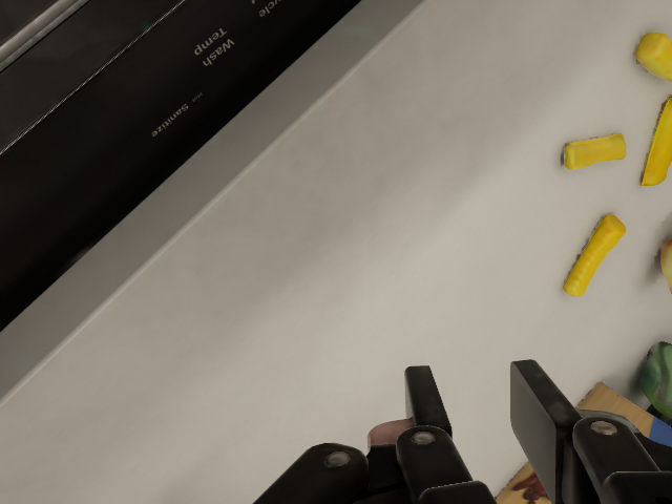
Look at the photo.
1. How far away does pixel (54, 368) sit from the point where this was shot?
approximately 17.5 centimeters
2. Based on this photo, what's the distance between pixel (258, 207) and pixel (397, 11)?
approximately 8.4 centimeters
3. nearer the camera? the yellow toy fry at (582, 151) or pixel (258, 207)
pixel (258, 207)
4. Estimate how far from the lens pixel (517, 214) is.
approximately 29.9 centimeters
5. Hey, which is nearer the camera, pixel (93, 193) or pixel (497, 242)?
pixel (93, 193)
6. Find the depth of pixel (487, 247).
approximately 29.5 centimeters
